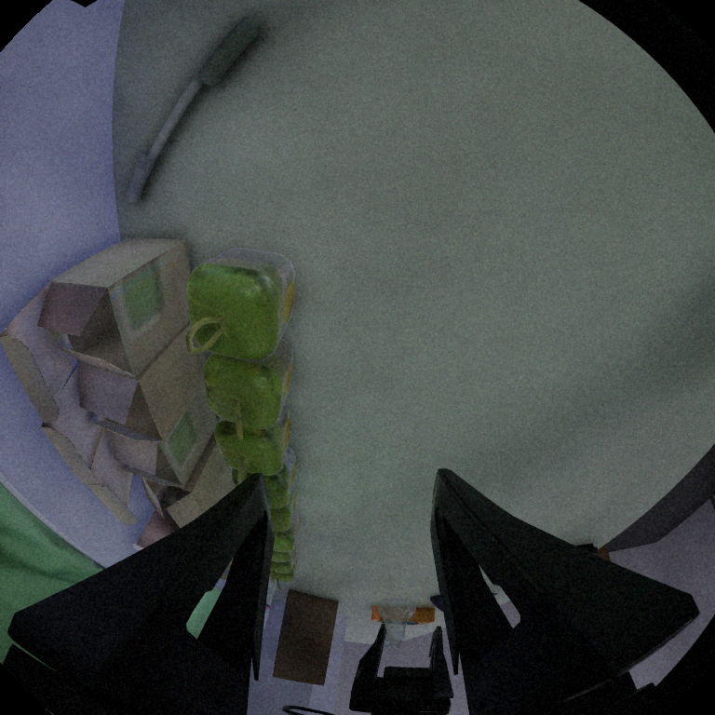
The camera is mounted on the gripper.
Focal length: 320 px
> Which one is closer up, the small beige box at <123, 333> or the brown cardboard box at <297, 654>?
That's the small beige box.
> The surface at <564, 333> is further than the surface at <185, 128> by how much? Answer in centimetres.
Depth difference is 4.3 centimeters.
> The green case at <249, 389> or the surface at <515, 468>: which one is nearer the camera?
The closer one is the green case at <249, 389>.
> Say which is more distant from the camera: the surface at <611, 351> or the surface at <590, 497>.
The surface at <590, 497>, by depth.
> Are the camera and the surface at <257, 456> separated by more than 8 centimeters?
Yes.
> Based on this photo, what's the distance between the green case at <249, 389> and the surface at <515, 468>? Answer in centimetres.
About 21.9 centimeters, straight-line.
